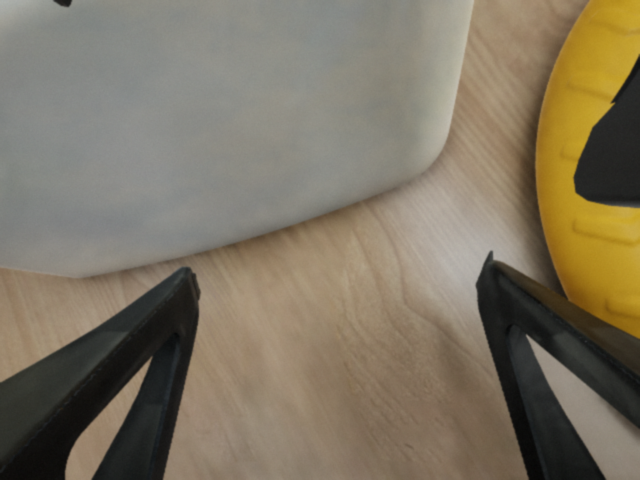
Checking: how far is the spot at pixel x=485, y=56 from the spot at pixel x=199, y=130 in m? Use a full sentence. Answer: The distance from the spot at pixel x=485, y=56 to the spot at pixel x=199, y=130 is 0.157 metres.
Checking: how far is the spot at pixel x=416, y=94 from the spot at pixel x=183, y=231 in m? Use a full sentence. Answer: The distance from the spot at pixel x=416, y=94 to the spot at pixel x=183, y=231 is 0.114 metres.
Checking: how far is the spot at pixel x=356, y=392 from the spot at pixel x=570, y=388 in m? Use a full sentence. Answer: The distance from the spot at pixel x=356, y=392 to the spot at pixel x=570, y=388 is 0.090 metres.
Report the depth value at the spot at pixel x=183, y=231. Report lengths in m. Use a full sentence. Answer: The image puts the spot at pixel x=183, y=231 at a depth of 0.163 metres.
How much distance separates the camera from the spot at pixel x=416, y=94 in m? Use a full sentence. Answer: Along the camera's viewing axis, the spot at pixel x=416, y=94 is 0.113 metres out.
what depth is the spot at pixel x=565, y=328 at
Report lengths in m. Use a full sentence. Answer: The spot at pixel x=565, y=328 appears at a camera distance of 0.072 metres.
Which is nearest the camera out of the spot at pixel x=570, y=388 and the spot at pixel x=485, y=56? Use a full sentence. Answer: Looking at the spot at pixel x=570, y=388 and the spot at pixel x=485, y=56, what sits nearer the lens is the spot at pixel x=570, y=388.
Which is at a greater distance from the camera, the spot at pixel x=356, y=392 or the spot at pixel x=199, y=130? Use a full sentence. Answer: Of the spot at pixel x=356, y=392 and the spot at pixel x=199, y=130, the one sitting further away is the spot at pixel x=356, y=392.
